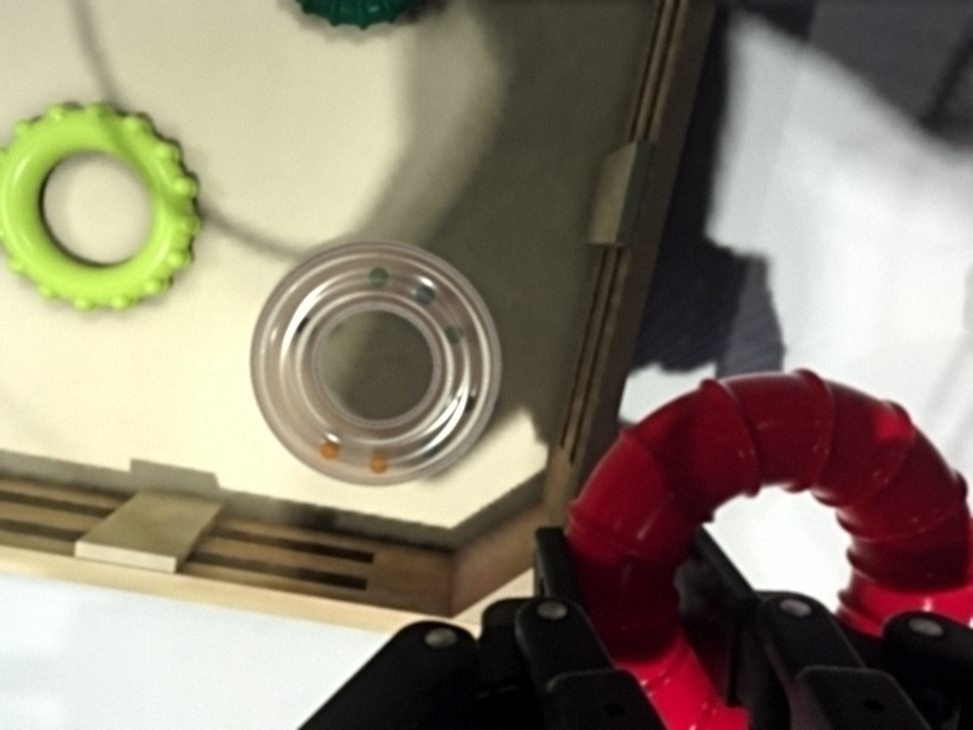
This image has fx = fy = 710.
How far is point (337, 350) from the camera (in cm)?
25.4
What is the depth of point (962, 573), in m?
0.147
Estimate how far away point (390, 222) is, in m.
0.247
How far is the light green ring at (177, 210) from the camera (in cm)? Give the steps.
Physical span ~ 6.6 cm
Edge pixels: (101, 103), (101, 307)
Span in pixels = 307 - 103 = 204 px
Distance from the camera = focal length * physical span / span in pixels = 710 * 6.6 / 204 = 23.0 cm
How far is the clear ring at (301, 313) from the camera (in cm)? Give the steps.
Physical span ~ 8.3 cm
Edge pixels: (286, 275), (463, 452)
Span in pixels = sqrt((463 - 286)**2 + (452 - 275)**2) = 250 px
Distance from the camera = focal length * physical span / span in pixels = 710 * 8.3 / 250 = 23.6 cm
